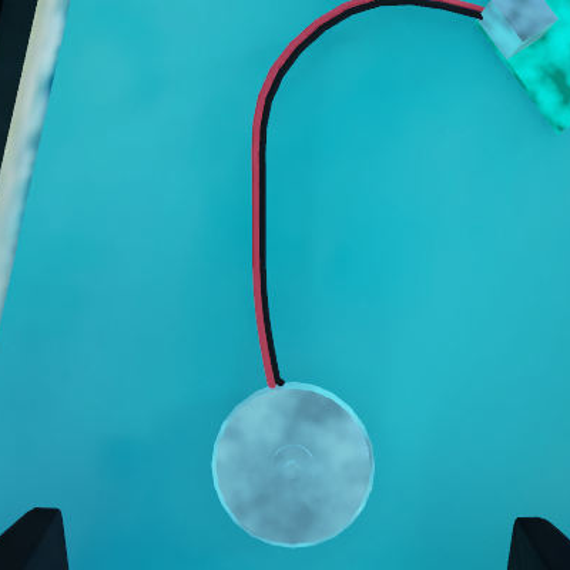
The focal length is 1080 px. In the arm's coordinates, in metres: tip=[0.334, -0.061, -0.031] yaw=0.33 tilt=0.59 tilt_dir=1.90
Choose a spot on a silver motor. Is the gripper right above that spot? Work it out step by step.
Silver motor: at (282, 439)
Where the gripper would land: (285, 502)
Gap right in the picture ≈ -0.001 m
Gap up in the picture ≈ 0.009 m
Picture right, in the arm's axes = (cos(yaw), sin(yaw)) = (cos(0.33), sin(0.33)) = (0.946, 0.324)
Picture up, in the arm's axes = (-sin(yaw), cos(yaw)) = (-0.324, 0.946)
Move = gap right * picture right + gap up * picture up = -0.001 * (0.946, 0.324) + 0.009 * (-0.324, 0.946) = (-0.004, 0.008) m
New position = tip + move = (0.334, -0.061) + (-0.004, 0.008) = (0.330, -0.053) m
Length of the move = sqrt((-0.004)^2 + 0.008^2) = 0.009 m
Lined up (within 0.02 m)? 0.009 < 0.02, so yes
